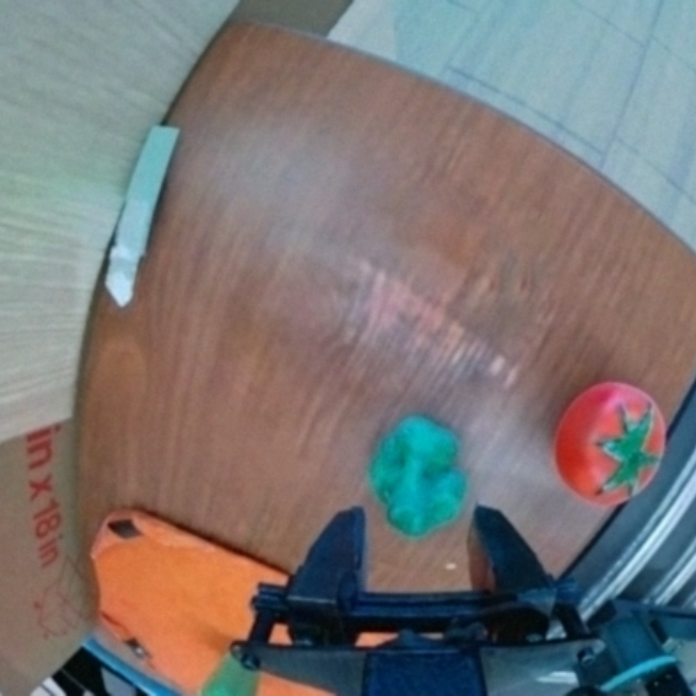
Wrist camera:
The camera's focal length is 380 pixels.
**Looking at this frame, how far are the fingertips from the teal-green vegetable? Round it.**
0.03 meters

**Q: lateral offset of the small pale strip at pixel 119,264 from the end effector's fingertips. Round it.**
0.17 meters to the left

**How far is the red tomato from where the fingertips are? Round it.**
0.09 meters

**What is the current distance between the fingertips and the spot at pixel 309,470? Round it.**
0.08 meters

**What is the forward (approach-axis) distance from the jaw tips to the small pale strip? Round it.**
0.06 meters

